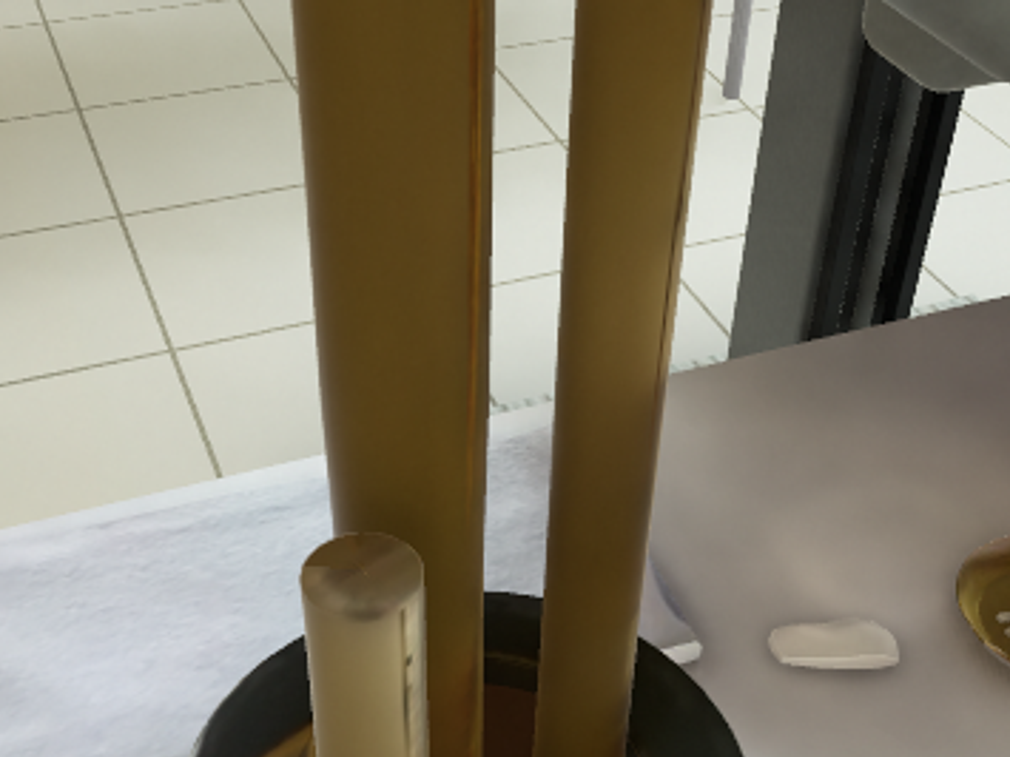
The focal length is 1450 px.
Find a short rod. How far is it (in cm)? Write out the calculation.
Location: (348, 610)
Opposite edges: (313, 724), (426, 720)
Apparent span = √((426 - 313)² + (724 - 720)²) = 113 px
Physical span ≈ 2.5 cm
Depth = focal length · physical span / apparent span = 1450 · 2.5 / 113 = 32.1 cm
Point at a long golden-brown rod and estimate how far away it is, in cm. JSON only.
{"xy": [584, 749], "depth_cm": 37.9}
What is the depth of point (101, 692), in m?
0.58
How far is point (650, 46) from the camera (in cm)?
25.3
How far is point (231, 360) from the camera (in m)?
2.19
